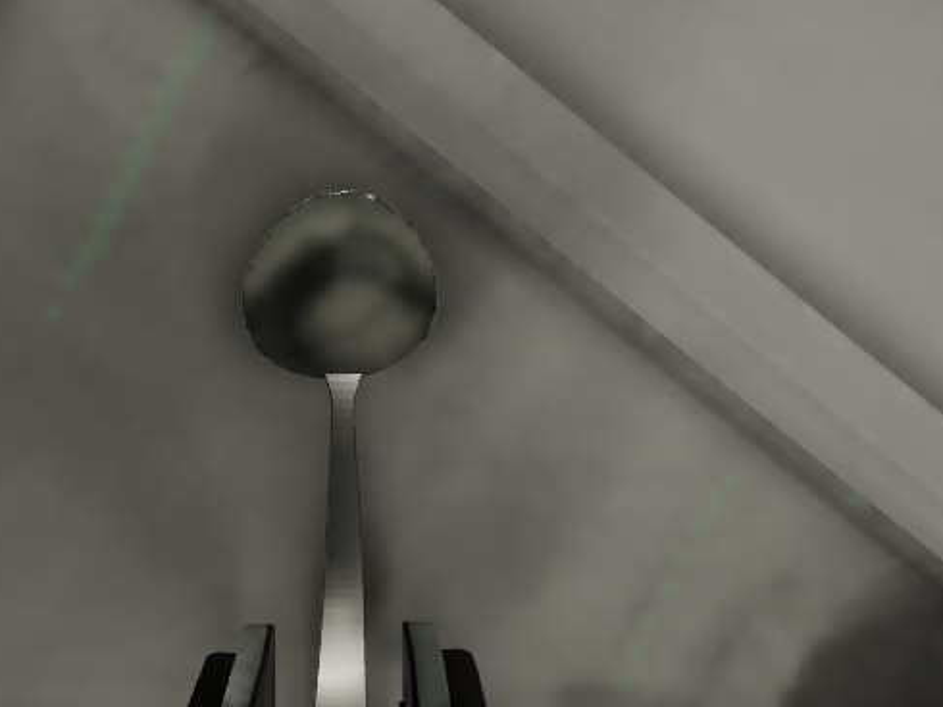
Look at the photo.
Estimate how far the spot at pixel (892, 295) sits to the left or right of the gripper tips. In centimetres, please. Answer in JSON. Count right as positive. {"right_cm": 12.1}
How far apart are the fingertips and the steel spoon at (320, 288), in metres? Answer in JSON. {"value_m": 0.075}
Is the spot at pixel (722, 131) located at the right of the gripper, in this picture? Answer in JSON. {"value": true}
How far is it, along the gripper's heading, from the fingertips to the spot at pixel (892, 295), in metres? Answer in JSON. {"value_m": 0.022}
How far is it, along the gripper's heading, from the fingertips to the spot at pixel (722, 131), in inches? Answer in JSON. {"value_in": 0.9}
